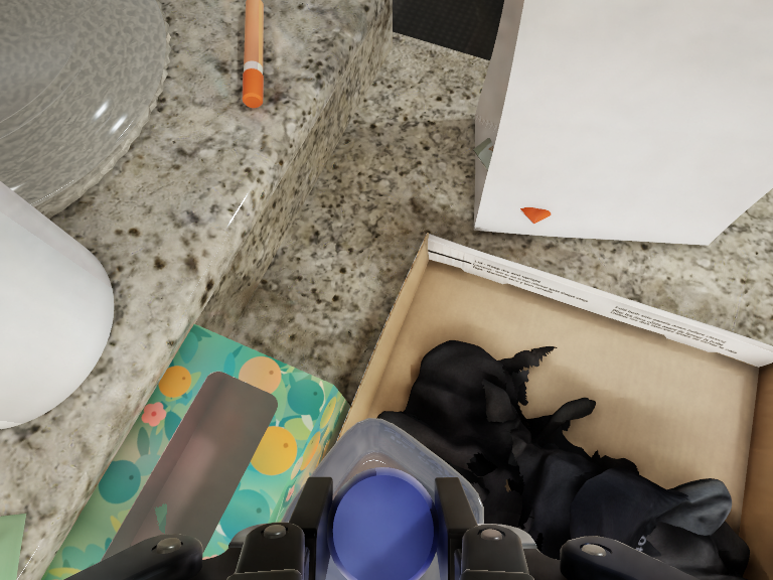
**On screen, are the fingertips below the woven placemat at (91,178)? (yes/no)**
yes

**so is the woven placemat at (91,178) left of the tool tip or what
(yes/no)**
yes

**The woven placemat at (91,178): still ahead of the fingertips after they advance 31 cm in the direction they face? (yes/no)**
no

